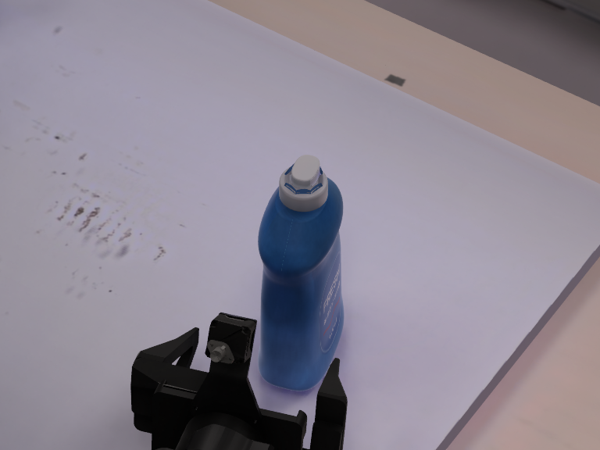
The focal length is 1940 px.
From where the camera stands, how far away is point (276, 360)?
4.605 feet

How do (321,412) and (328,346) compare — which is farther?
(328,346)

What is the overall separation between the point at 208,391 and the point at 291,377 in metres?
0.163

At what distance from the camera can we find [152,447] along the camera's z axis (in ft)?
4.286

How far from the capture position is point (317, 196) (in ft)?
4.347

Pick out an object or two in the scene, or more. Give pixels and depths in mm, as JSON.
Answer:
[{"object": "blue plastic bottle", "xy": [316, 273], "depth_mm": 1349}]

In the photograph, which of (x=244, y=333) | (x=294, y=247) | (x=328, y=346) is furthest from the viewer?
(x=328, y=346)

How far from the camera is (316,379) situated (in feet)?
4.683

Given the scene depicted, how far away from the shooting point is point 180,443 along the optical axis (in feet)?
4.144

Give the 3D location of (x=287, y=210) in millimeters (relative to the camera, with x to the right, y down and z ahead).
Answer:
(-8, -10, 1333)

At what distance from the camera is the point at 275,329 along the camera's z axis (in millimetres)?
1381

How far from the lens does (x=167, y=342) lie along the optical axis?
1331mm

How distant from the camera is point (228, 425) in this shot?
4.136 ft

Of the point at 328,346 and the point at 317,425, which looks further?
the point at 328,346

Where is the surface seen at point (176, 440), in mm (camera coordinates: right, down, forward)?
(-82, 143, 1297)

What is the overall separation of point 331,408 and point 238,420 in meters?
0.064

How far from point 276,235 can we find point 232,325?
0.126 metres

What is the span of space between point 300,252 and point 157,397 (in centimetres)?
14.1
